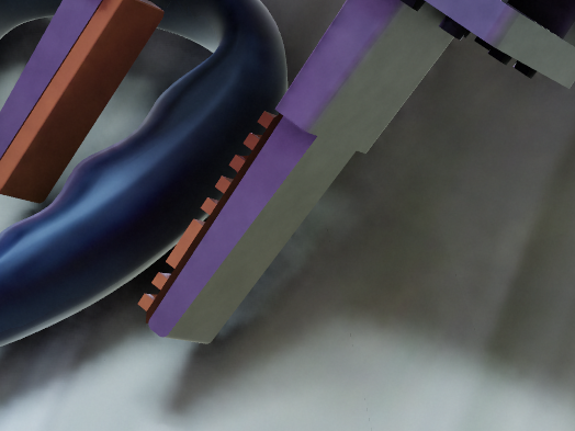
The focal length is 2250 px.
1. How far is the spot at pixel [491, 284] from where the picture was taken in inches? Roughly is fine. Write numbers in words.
Fifteen inches.
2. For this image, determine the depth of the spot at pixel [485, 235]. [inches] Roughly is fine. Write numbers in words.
Fifteen inches.
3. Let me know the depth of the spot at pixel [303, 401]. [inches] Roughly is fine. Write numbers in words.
Fourteen inches.
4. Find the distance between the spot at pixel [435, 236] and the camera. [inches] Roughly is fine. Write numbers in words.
Fifteen inches.
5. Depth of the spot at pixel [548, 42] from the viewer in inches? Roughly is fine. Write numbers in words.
Thirteen inches.
